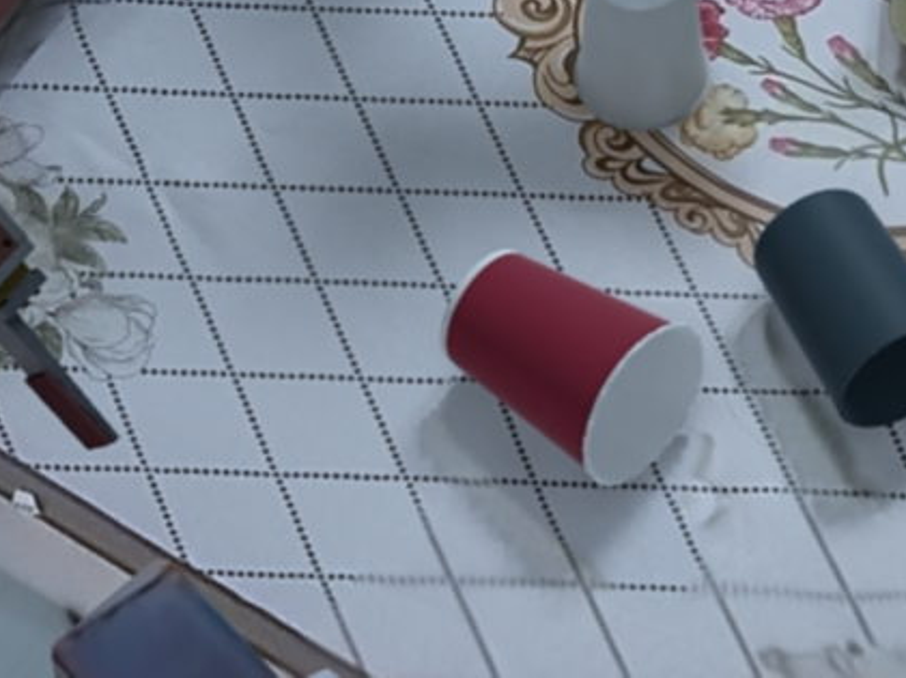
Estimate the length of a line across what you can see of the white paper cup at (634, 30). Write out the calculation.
Actual size ~ 6.0 cm
Opposite edges: (583, 30), (701, 30)
Size in pixels = 701 - 583 = 118 px
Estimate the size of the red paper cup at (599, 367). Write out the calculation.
Actual size ~ 12.9 cm
Opposite edges: (476, 264), (677, 432)
Size in pixels = sqrt((677 - 476)**2 + (432 - 264)**2) = 262 px
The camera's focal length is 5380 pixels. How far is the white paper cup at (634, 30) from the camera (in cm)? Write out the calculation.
Distance from the camera = focal length * actual size / size in pixels = 5380 * 6.0 / 118 = 273.6 cm
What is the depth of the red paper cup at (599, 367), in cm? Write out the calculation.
Distance from the camera = focal length * actual size / size in pixels = 5380 * 12.9 / 262 = 264.9 cm
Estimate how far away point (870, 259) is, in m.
2.62
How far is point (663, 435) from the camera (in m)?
2.63
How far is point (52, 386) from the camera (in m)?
2.32
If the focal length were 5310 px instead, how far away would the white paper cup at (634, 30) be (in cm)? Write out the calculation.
Distance from the camera = focal length * actual size / size in pixels = 5310 * 6.0 / 118 = 270.0 cm
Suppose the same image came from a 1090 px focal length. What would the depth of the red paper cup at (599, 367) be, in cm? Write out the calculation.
Distance from the camera = focal length * actual size / size in pixels = 1090 * 12.9 / 262 = 53.7 cm
